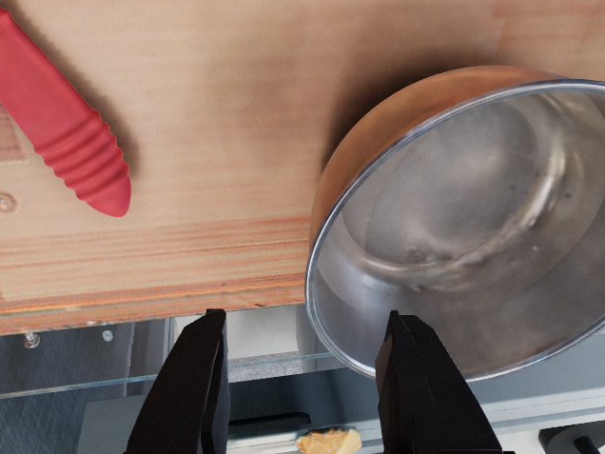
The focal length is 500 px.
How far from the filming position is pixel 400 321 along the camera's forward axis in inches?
4.86

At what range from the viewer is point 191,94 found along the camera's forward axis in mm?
157

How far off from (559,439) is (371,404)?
20.6cm

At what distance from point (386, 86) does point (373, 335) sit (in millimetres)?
92

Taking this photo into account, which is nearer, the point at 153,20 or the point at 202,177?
the point at 153,20

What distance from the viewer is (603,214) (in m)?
0.185

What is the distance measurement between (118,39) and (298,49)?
0.053m

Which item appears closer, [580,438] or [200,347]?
[200,347]

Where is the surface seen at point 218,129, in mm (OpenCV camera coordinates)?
(-28, -32, 165)

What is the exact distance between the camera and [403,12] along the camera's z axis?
0.502ft

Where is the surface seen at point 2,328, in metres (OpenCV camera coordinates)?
(-0.124, 0.042, 0.202)

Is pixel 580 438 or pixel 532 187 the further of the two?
pixel 580 438

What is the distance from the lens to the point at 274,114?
166mm

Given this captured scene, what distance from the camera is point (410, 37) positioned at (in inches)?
6.22

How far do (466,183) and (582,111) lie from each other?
44 mm

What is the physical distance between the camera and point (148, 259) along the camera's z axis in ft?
0.634

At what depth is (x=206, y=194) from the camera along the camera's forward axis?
18.0 cm
